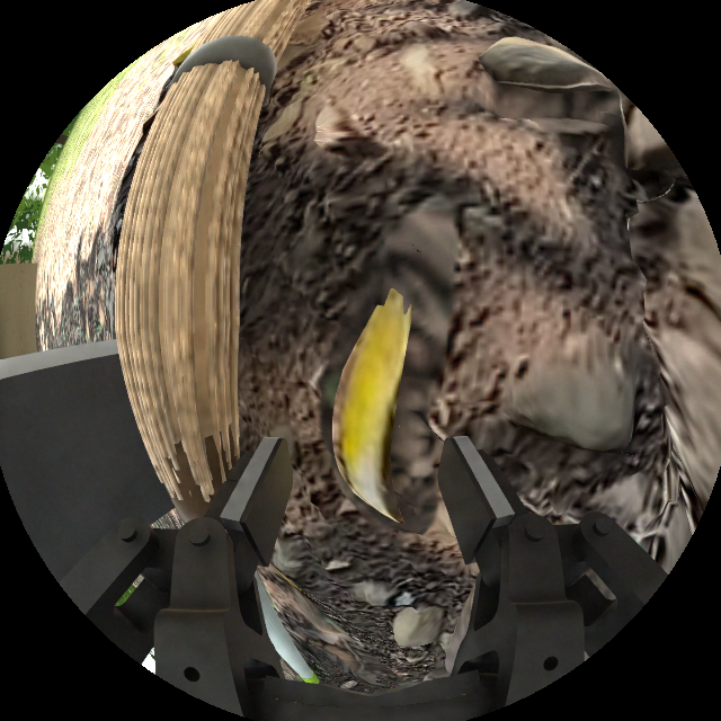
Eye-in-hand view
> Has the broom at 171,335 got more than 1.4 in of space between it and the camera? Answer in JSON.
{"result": true}
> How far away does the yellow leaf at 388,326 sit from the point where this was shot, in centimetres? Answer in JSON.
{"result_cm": 9.9}
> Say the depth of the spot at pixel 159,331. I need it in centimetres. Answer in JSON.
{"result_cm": 6.4}
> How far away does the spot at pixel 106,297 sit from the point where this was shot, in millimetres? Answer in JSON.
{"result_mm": 529}
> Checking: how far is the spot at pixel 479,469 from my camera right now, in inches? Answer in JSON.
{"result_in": 2.4}
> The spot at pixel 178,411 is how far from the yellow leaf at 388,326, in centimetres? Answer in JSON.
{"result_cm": 8.3}
